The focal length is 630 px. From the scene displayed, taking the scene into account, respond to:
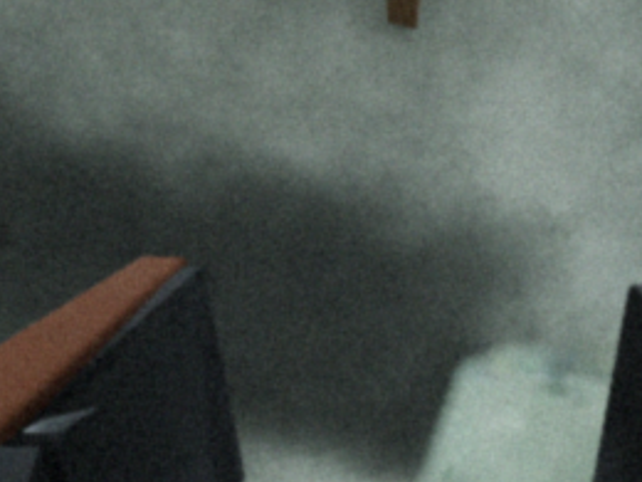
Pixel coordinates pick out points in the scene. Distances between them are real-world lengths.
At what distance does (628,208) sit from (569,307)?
0.527ft

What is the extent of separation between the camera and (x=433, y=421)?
0.885m

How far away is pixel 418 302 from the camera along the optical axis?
34.94 inches

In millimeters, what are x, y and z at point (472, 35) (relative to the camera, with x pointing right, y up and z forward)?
(213, 268, 878)

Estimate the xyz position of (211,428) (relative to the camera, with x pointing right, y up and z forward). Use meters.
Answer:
(-0.011, -0.019, 0.063)

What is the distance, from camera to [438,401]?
884mm

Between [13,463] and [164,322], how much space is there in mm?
19

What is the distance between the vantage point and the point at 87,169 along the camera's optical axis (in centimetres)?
94.8

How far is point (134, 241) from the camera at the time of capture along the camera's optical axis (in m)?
0.940

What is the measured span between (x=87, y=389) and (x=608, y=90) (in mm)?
937

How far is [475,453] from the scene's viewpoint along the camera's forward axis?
2.875 feet

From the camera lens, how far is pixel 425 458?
88.6 cm

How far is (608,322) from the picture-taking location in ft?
2.792

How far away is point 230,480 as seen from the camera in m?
0.066

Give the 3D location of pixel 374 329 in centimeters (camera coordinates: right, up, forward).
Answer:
(8.2, -13.3, 89.6)

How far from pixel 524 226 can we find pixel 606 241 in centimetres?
11.9
